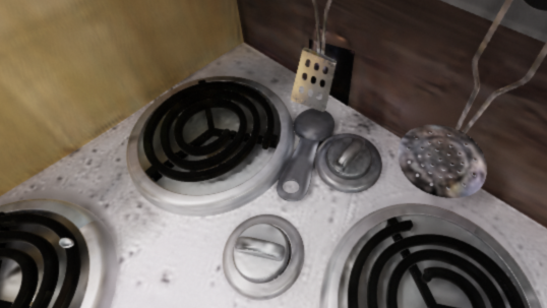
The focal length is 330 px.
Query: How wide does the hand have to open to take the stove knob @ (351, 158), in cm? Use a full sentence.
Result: The physical width of the stove knob @ (351, 158) comes out to 3.6 cm.
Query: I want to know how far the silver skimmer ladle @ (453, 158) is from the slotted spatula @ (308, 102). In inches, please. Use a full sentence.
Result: The Euclidean distance from the silver skimmer ladle @ (453, 158) to the slotted spatula @ (308, 102) measures 3.8 in.
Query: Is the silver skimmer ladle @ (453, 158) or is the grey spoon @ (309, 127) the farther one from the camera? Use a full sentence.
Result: Comparing how far the silver skimmer ladle @ (453, 158) and the grey spoon @ (309, 127) are from the camera, the farther is the grey spoon.
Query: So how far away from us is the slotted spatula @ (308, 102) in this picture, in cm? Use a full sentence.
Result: Along the camera's viewing axis, the slotted spatula @ (308, 102) is 22.4 cm out.
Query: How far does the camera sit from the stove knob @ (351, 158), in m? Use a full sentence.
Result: In this image, the depth of the stove knob @ (351, 158) is roughly 0.251 m.
